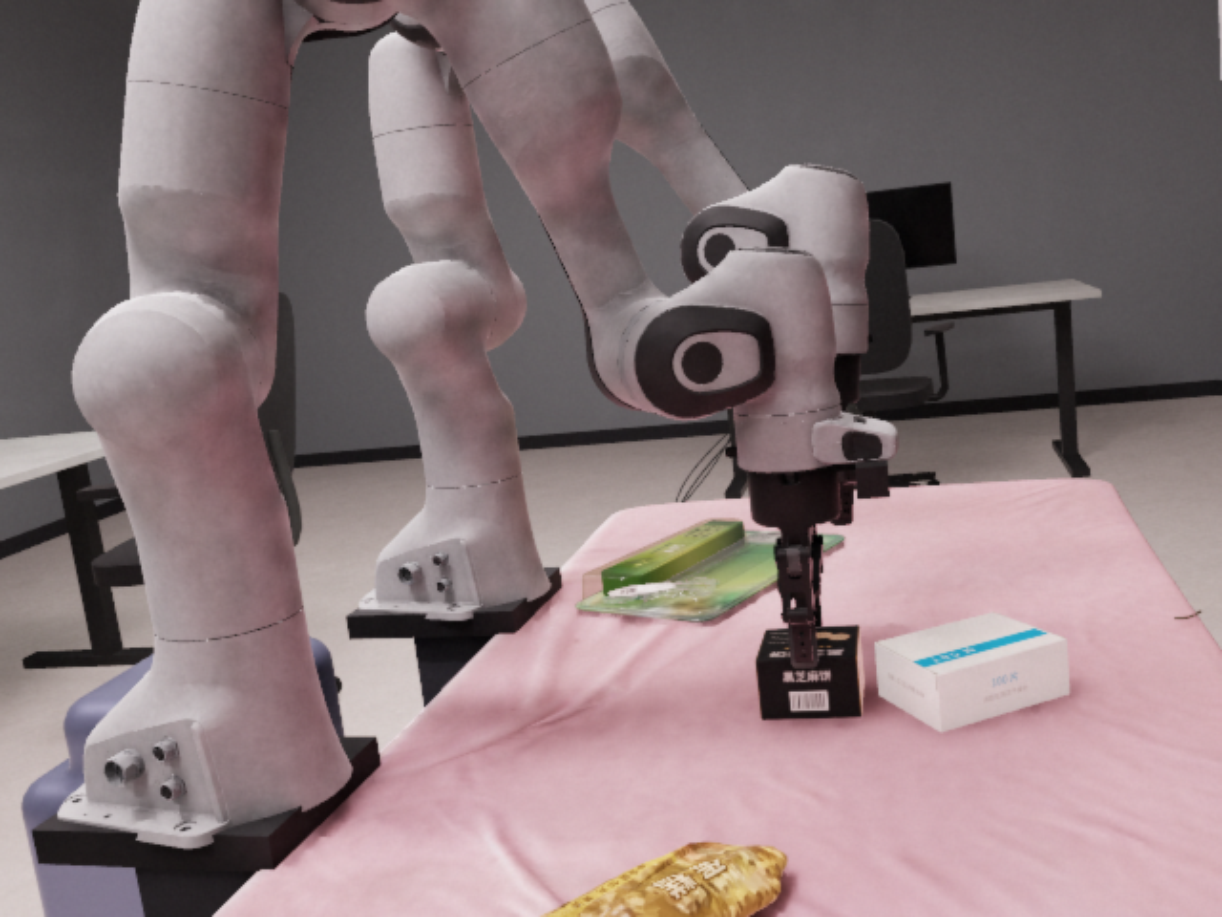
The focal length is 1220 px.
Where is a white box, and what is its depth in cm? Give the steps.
Location: (949, 686)
Edges: (878, 695), (1066, 646)
Span in pixels = √((1066 - 878)² + (695 - 646)²) = 194 px
Actual span ≈ 15.7 cm
Distance = focal length · actual span / span in pixels = 1220 · 15.7 / 194 = 98.7 cm
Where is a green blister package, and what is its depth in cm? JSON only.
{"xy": [707, 587], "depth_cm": 131.8}
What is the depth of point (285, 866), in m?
0.865
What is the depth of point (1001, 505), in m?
1.635
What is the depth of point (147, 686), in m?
0.909
